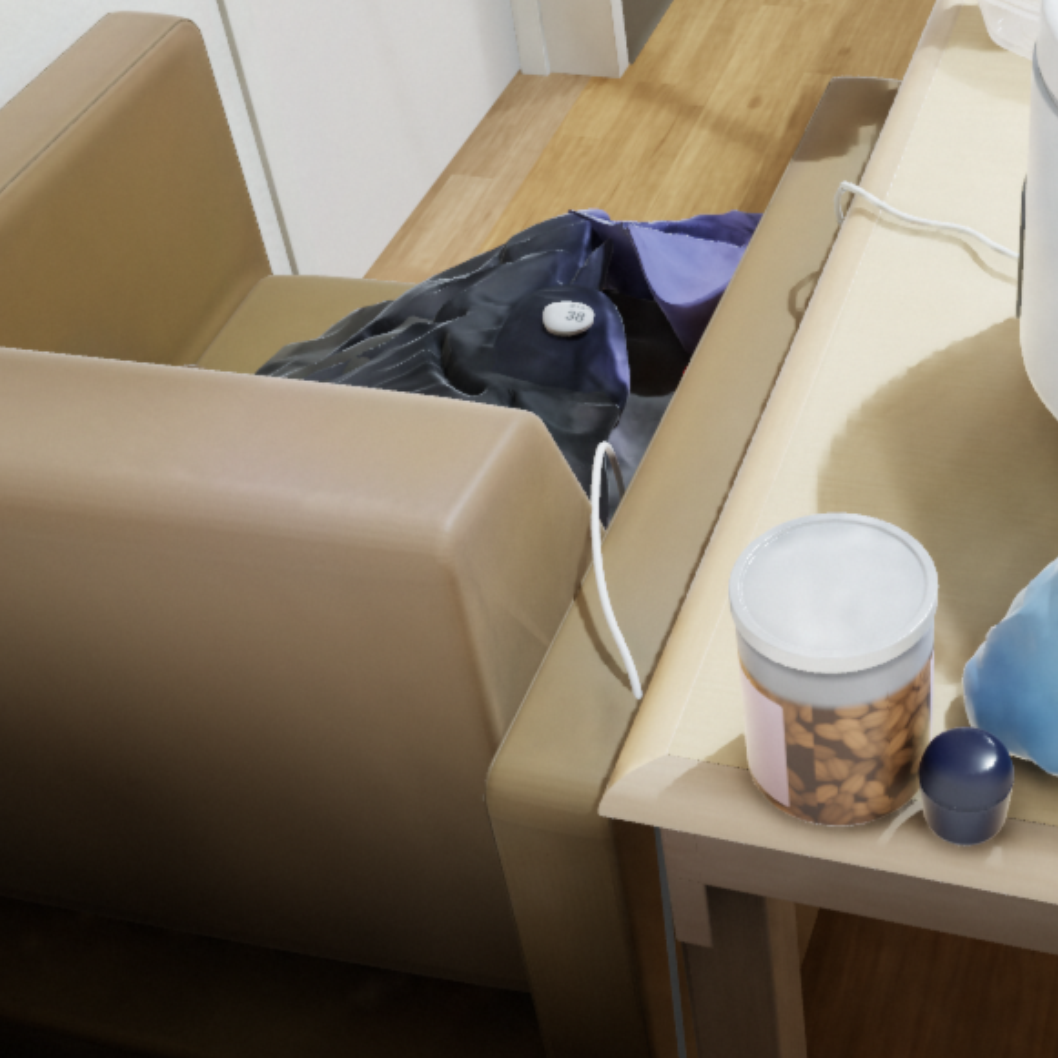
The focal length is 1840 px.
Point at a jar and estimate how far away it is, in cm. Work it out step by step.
Pixel: (853, 738)
Opposite edges: (833, 513), (833, 826)
Apparent span = 826 - 513 = 313 px
Physical span: about 13.9 cm
Distance = focal length * physical span / apparent span = 1840 * 13.9 / 313 = 81.7 cm
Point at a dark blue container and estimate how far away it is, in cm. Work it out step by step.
Pixel: (955, 773)
Opposite edges: (966, 726), (966, 844)
Apparent span = 844 - 726 = 118 px
Physical span: about 5.2 cm
Distance = focal length * physical span / apparent span = 1840 * 5.2 / 118 = 81.1 cm
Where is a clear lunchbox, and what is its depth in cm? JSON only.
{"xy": [1011, 22], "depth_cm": 128.9}
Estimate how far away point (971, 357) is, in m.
1.067
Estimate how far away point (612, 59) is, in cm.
287.1
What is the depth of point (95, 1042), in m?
1.325
